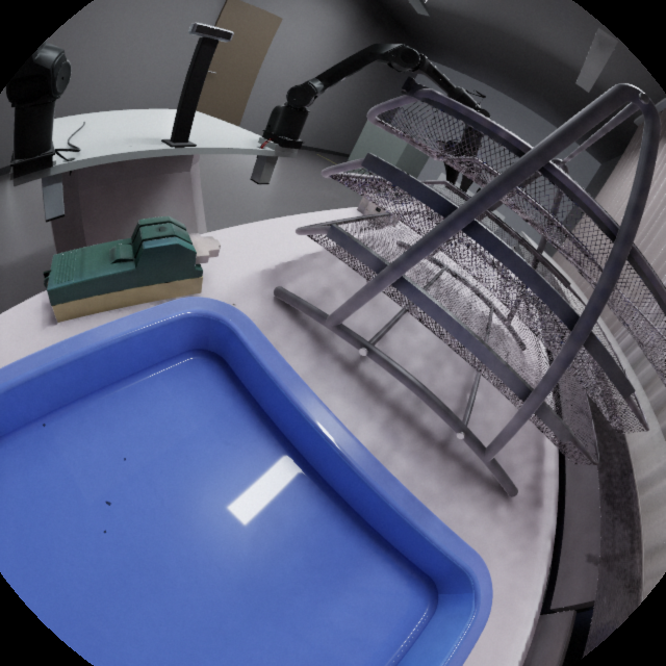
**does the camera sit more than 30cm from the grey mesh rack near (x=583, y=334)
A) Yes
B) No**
B

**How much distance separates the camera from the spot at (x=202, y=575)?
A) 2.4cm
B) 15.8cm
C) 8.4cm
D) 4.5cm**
C

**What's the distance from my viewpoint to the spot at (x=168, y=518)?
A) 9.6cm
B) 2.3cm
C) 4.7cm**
A

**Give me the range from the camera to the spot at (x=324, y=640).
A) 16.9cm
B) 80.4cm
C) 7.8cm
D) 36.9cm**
C

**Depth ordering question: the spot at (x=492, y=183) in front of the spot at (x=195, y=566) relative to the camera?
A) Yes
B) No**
B

